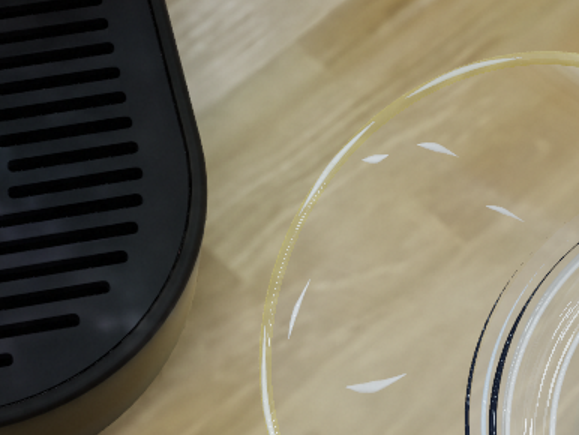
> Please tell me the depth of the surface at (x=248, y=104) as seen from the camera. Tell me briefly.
About 622mm.
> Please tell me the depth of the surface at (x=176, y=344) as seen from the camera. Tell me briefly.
About 587mm.
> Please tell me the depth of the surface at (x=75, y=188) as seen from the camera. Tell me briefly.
About 575mm.
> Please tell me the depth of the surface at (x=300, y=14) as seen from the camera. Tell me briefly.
About 636mm.
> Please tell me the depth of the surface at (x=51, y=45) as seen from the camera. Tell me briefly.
About 589mm.
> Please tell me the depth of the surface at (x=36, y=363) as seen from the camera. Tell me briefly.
About 551mm.
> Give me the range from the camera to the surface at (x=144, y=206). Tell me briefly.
Close to 571mm.
